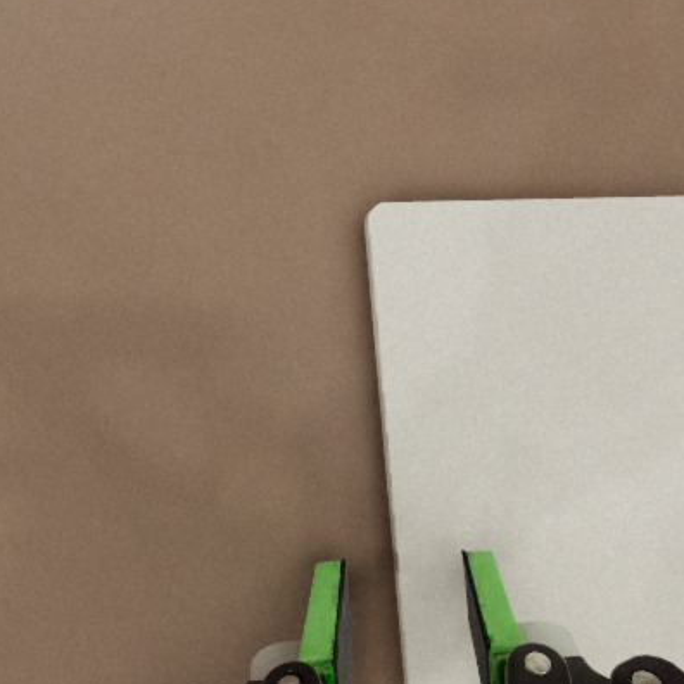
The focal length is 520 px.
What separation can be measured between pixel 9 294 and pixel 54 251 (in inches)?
0.59

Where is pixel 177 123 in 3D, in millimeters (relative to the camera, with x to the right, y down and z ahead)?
(-42, -57, 144)

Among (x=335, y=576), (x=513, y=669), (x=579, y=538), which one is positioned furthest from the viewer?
(x=579, y=538)

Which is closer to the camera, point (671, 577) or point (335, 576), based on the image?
point (335, 576)

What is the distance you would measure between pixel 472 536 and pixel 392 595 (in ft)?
0.100

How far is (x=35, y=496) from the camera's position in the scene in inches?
5.41

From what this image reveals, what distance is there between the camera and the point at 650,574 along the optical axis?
0.550ft

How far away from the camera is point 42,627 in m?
0.138

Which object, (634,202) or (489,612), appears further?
(634,202)

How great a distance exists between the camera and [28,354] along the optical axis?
0.137 m

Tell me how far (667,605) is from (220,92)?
21.5cm

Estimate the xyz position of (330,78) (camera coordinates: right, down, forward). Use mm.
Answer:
(-2, -74, 152)

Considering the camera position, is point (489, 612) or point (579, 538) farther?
point (579, 538)

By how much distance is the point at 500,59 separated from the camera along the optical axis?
163 millimetres

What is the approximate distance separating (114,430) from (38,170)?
6.7cm

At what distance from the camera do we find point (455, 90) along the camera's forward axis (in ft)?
0.524

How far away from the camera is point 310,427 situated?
0.497ft

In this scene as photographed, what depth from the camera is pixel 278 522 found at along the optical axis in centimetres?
15.0

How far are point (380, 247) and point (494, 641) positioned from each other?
0.101m

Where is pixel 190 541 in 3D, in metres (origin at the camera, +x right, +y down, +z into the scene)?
(-0.041, 0.055, 0.145)

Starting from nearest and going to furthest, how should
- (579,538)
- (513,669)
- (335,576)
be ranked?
1. (513,669)
2. (335,576)
3. (579,538)

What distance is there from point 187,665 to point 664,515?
0.157 metres

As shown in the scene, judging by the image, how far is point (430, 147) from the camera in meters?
0.158
